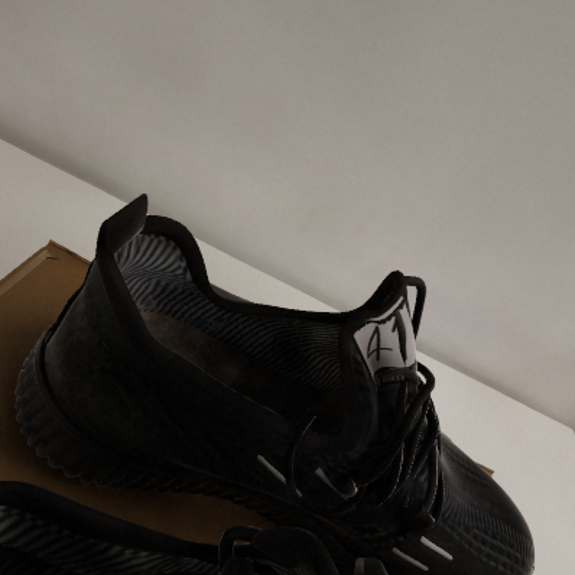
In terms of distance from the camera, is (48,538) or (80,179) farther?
(80,179)

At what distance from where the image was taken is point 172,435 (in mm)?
146

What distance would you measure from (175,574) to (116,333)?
0.08m

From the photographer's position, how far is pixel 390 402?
157 millimetres

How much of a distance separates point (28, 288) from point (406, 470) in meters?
0.20

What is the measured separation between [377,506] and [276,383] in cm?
7.8

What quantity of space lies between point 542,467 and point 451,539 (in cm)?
43.9

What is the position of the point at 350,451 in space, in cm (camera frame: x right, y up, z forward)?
(2.3, -6.1, 14.9)

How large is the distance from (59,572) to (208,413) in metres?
0.06

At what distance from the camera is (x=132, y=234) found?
0.415 feet

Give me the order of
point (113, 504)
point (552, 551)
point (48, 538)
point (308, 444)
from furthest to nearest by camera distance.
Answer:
point (552, 551)
point (113, 504)
point (308, 444)
point (48, 538)

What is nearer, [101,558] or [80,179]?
[101,558]

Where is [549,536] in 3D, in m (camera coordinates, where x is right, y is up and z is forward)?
(0.293, -0.280, 0.435)

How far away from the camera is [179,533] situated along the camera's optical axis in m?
0.18

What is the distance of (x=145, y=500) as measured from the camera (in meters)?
0.18

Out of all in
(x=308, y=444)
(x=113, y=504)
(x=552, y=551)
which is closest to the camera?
(x=308, y=444)

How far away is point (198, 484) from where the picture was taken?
0.554 feet

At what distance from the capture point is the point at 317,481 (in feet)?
0.50

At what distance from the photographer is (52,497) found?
9.5 cm

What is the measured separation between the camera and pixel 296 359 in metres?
0.21

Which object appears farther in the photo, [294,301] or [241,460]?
[294,301]

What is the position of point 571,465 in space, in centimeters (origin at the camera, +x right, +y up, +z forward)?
(38.8, -24.6, 54.1)

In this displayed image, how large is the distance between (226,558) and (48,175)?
483mm
